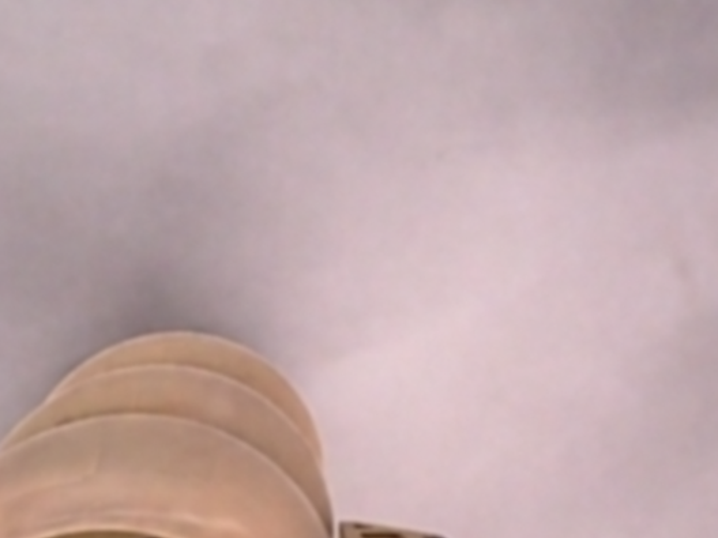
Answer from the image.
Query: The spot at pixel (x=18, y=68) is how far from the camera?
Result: 20.3 cm
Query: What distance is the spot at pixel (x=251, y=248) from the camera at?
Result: 25.2 cm
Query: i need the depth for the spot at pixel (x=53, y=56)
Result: 20.6 cm
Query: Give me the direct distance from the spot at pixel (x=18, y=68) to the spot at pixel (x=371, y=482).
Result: 26.3 cm
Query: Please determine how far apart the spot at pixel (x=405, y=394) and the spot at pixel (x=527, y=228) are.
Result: 11.5 cm
